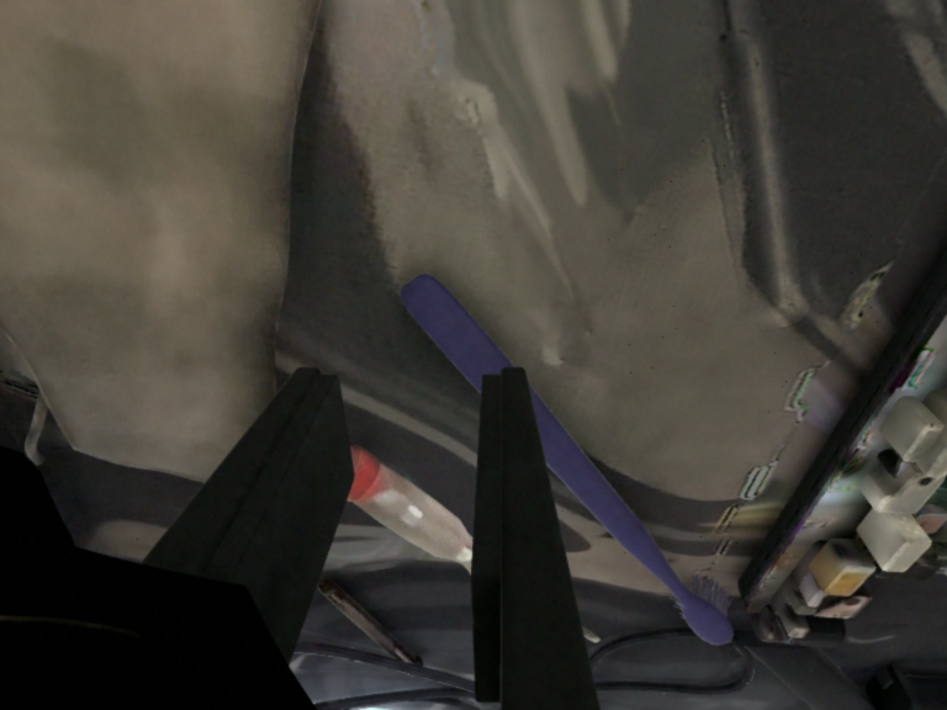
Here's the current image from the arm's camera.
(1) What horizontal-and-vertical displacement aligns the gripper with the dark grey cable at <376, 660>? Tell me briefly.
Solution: Slide 35 mm to the left and 157 mm down.
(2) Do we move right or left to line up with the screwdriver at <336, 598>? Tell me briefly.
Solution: Pretty sure it's left.
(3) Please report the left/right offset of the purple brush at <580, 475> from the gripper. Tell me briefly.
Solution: 39 mm to the right or so.
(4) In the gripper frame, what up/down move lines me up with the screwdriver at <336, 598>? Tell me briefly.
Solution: Move 120 mm down.
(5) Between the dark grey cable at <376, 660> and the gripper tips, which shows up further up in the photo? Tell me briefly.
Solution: The gripper tips are further up in the photo.
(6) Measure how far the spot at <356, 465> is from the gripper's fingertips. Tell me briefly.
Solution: The gap is 68 mm.
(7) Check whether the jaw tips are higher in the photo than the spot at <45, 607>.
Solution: Yes.
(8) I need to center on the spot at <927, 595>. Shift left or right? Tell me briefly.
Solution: Right, as far as I can tell.
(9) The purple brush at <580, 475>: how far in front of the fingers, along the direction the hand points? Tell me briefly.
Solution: 48 mm forward.
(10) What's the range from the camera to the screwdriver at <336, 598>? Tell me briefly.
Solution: It's 204 mm away.
